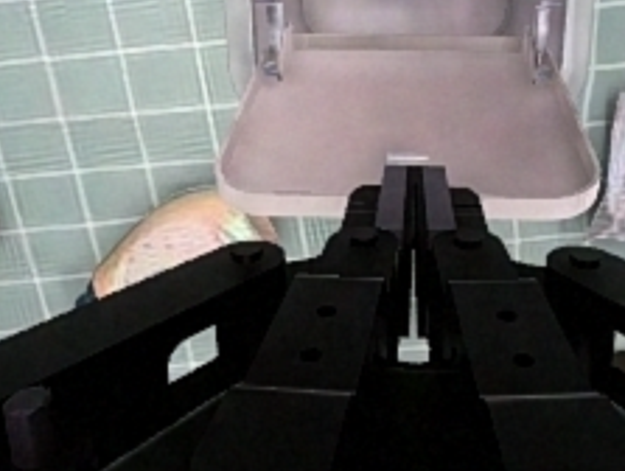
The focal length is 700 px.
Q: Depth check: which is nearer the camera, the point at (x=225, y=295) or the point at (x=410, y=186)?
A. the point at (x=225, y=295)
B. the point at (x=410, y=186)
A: A.
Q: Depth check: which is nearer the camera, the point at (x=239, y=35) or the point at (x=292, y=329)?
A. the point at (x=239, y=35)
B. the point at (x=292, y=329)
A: B.
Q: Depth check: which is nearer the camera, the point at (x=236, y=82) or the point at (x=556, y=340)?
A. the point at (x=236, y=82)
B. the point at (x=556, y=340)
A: B.
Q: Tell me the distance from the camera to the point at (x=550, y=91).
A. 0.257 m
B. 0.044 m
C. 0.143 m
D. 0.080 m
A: A.
